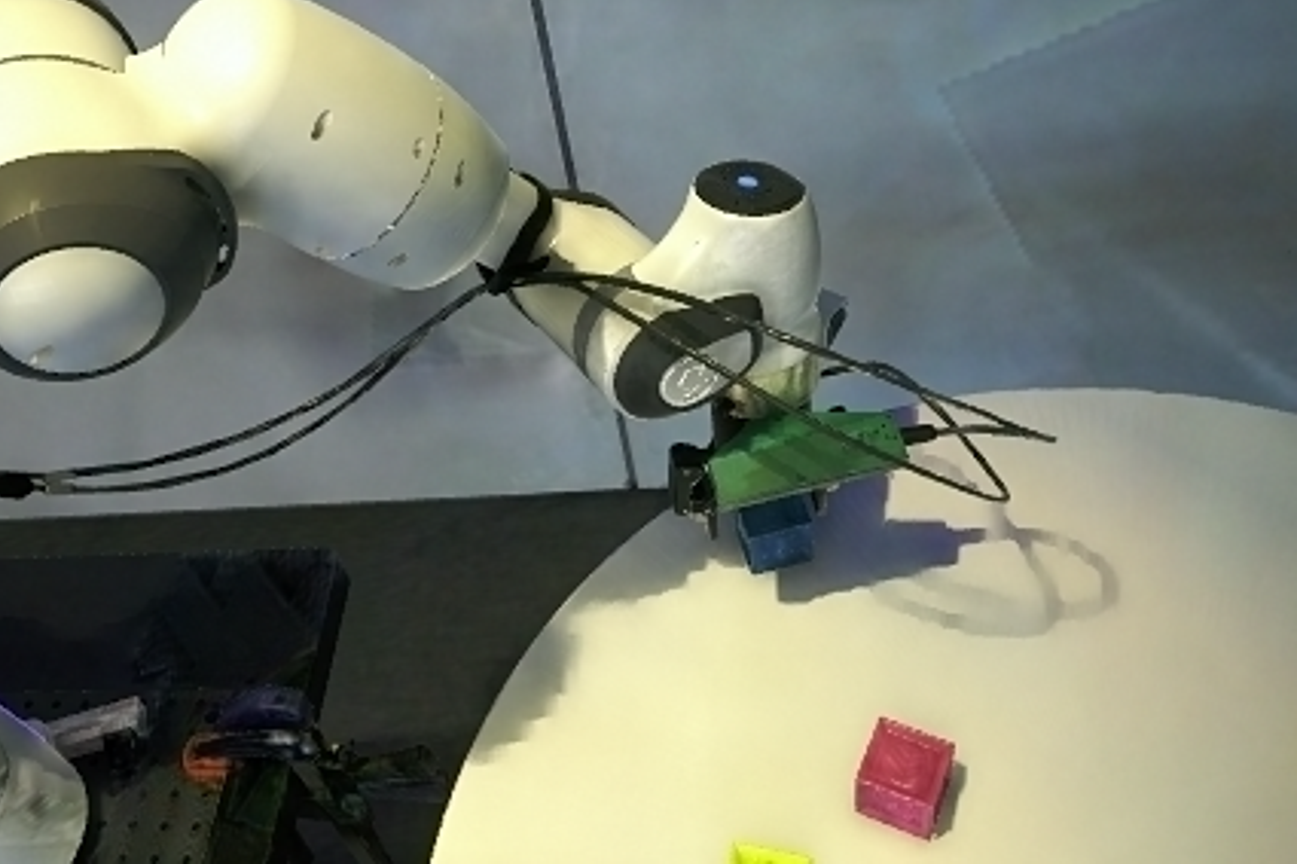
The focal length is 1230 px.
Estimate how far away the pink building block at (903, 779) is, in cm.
90.4
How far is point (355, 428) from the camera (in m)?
2.013
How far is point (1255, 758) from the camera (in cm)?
86.2
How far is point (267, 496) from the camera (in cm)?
217.6
